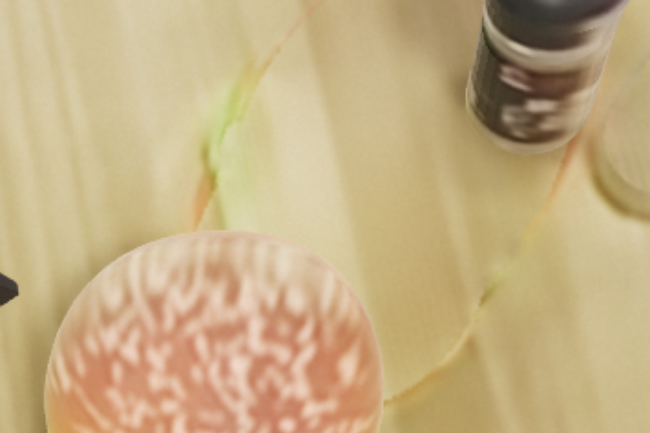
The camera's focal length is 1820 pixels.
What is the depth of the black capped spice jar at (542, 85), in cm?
57.3
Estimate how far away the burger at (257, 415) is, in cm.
48.9
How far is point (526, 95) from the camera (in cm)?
53.8
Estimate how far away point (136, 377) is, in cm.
47.4
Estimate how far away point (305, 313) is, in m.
0.483
